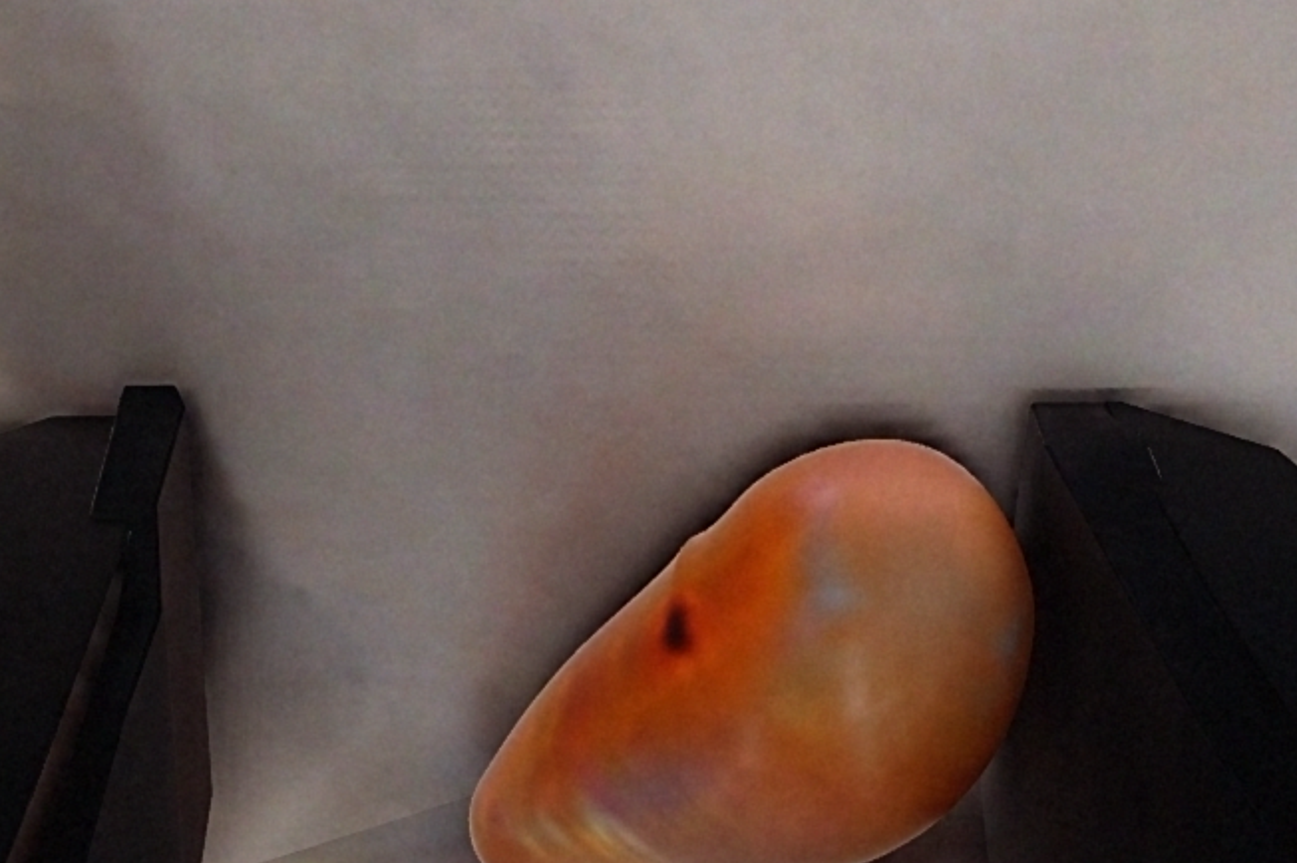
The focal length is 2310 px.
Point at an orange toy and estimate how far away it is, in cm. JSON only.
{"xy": [657, 746], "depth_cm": 10.9}
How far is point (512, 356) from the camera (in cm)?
11.2
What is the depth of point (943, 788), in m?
0.107
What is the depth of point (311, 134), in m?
0.104
